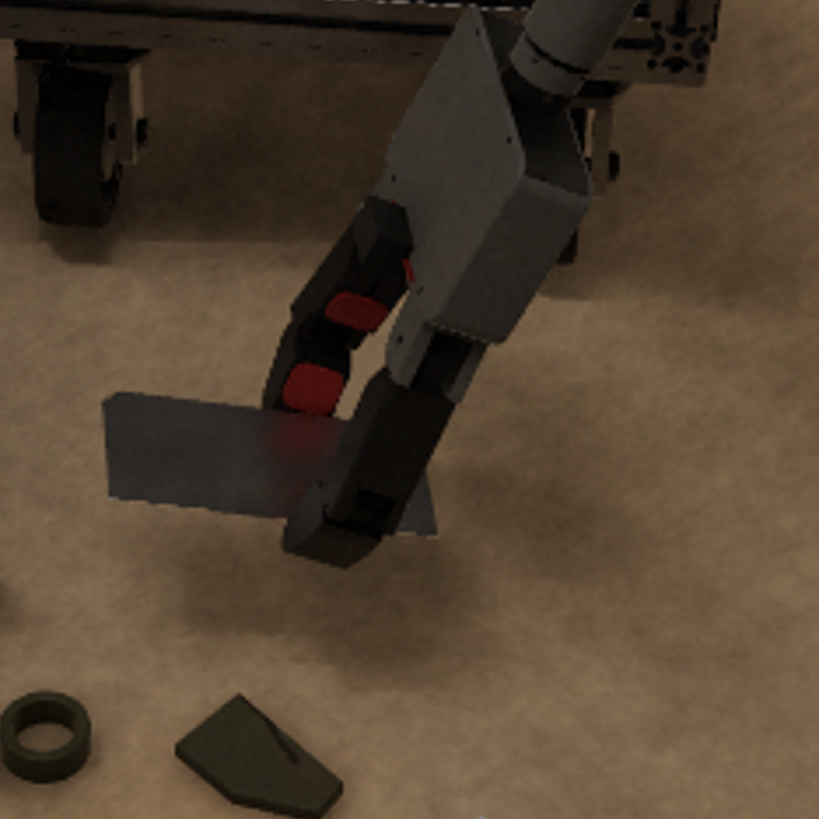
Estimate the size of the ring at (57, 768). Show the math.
True size: about 5.7 cm
Edges: (43, 689), (43, 784)
Size in the image = 784 - 689 = 95 px
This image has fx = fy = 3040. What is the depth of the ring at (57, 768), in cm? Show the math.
Distance = focal length * true size / size in the image = 3040 * 5.7 / 95 = 182.4 cm
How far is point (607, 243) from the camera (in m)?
2.14
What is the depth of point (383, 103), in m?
2.27
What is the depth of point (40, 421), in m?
2.00
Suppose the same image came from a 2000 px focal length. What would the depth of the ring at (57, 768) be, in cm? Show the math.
Distance = focal length * true size / size in the image = 2000 * 5.7 / 95 = 120.0 cm
